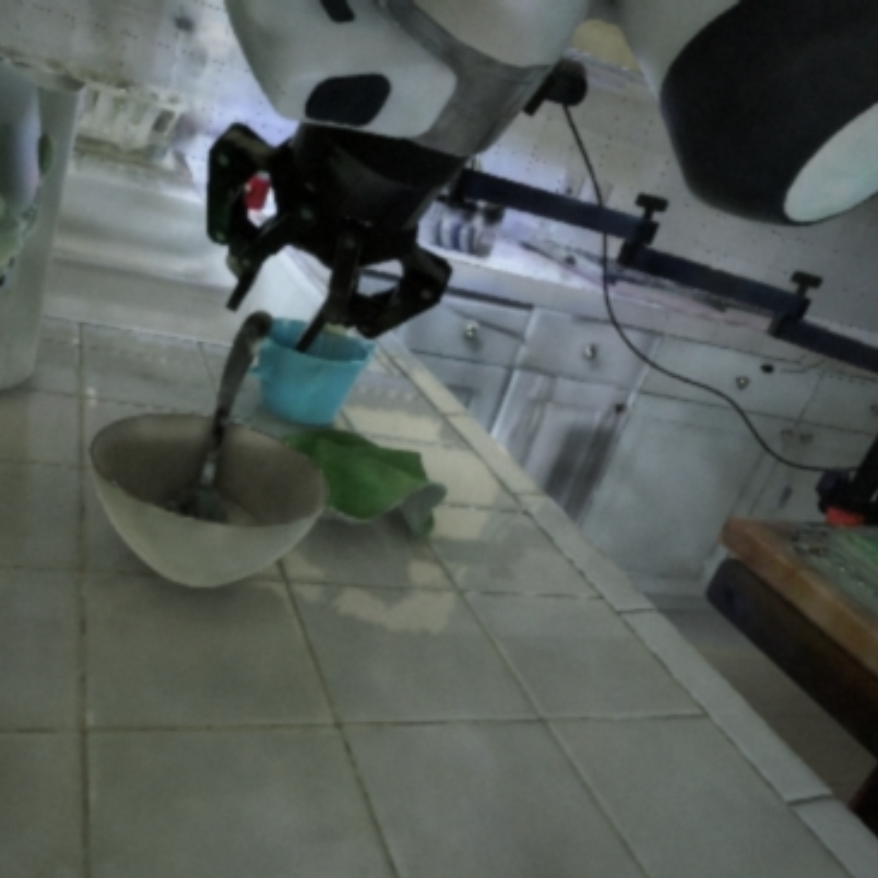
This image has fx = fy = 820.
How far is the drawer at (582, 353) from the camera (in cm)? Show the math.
Physical span ≈ 14.9 cm
Edge pixels: (578, 379), (590, 317)
Span in pixels = √((590 - 578)² + (379 - 317)²) = 63 px
Distance from the camera = focal length · physical span / span in pixels = 820 · 14.9 / 63 = 193.9 cm
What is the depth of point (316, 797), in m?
0.334
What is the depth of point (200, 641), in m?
0.401
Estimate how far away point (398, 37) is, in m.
0.304
